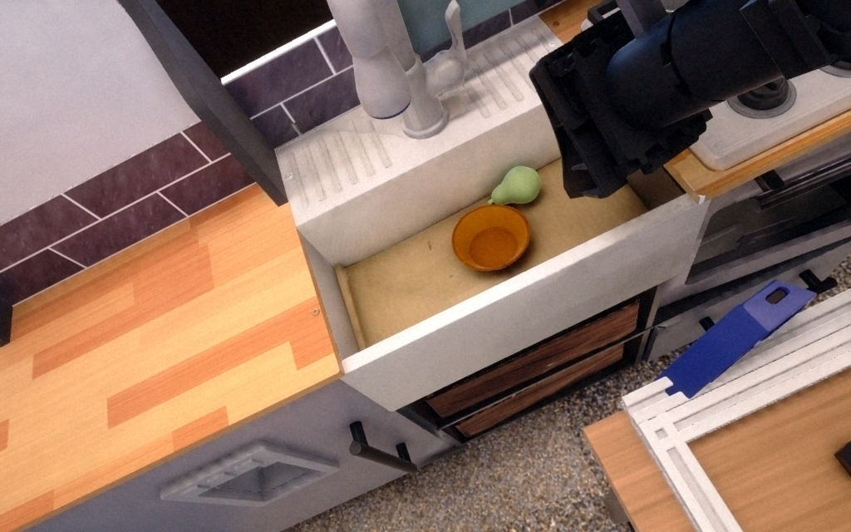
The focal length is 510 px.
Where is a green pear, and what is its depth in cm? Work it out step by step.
Pixel: (525, 183)
Edge pixels: (498, 185), (541, 185)
Size in pixels = 541 - 498 = 43 px
Physical size ≈ 4.5 cm
Depth = focal length × physical size / size in pixels = 510 × 4.5 / 43 = 53.4 cm
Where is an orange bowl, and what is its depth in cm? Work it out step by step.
Pixel: (509, 229)
Edge pixels: (451, 237), (530, 237)
Size in pixels = 530 - 451 = 79 px
Physical size ≈ 8.1 cm
Depth = focal length × physical size / size in pixels = 510 × 8.1 / 79 = 52.3 cm
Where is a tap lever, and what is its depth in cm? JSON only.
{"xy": [450, 69], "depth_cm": 46.5}
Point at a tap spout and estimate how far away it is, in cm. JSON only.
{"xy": [382, 79], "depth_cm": 31.5}
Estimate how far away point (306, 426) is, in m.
0.505
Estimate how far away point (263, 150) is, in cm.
51.6
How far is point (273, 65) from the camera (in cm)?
48.3
